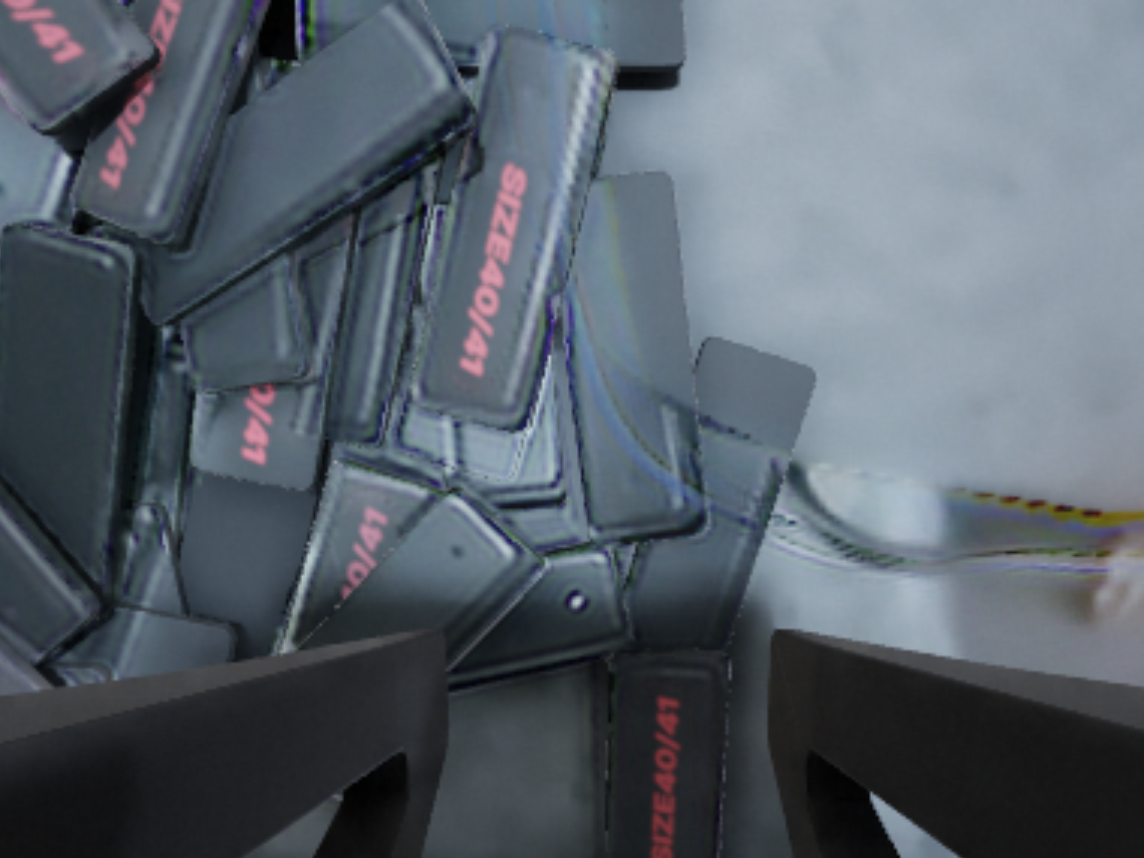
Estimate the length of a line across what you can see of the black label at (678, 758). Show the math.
Real size ≈ 2.3 cm
Endpoints: (608, 756), (725, 760)
Size in pixels = √((725 − 608)² + (760 − 756)²) = 117 px
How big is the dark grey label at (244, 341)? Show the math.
Real size ≈ 1.8 cm
Endpoints: (235, 283), (252, 385)
Size in pixels = √((252 − 235)² + (385 − 283)²) = 103 px
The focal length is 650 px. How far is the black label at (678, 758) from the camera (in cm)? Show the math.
Depth = focal length × real size / size in pixels = 650 × 2.3 / 117 = 12.8 cm
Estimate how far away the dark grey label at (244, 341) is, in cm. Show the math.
Depth = focal length × real size / size in pixels = 650 × 1.8 / 103 = 11.4 cm
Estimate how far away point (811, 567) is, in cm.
13.1
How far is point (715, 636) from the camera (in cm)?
12.9
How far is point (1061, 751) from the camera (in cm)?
2.9
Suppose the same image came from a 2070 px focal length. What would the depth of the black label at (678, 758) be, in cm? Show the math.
Depth = focal length × real size / size in pixels = 2070 × 2.3 / 117 = 40.7 cm
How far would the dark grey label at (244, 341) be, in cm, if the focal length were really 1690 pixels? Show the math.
Depth = focal length × real size / size in pixels = 1690 × 1.8 / 103 = 29.5 cm
